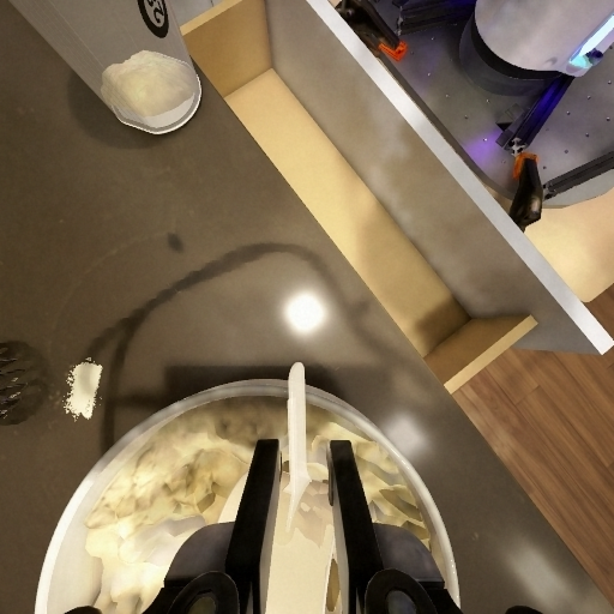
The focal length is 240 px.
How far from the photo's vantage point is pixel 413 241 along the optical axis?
0.353 m

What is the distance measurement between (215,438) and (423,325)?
322 millimetres

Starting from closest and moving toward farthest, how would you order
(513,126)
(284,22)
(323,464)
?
(323,464)
(284,22)
(513,126)

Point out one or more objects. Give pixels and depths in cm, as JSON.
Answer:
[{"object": "white bowl", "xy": [74, 584], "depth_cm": 9.9}]

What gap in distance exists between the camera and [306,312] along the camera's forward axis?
0.173 metres

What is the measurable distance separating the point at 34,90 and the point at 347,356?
1.044 feet

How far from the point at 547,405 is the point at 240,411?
154.5 centimetres

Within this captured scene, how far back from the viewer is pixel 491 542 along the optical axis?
0.159 meters

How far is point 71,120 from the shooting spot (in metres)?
0.185

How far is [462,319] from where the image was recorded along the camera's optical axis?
347mm

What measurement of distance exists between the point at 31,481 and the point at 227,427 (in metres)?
0.170

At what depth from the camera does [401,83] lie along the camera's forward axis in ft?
1.122

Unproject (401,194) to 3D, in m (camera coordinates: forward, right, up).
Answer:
(0.314, 0.124, 0.148)

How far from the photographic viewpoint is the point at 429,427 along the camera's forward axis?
0.544ft

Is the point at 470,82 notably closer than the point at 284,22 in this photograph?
No

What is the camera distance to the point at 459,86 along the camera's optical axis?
0.333 meters

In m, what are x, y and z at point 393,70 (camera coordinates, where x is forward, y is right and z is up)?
(0.339, 0.124, 0.337)

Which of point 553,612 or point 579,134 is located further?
point 579,134
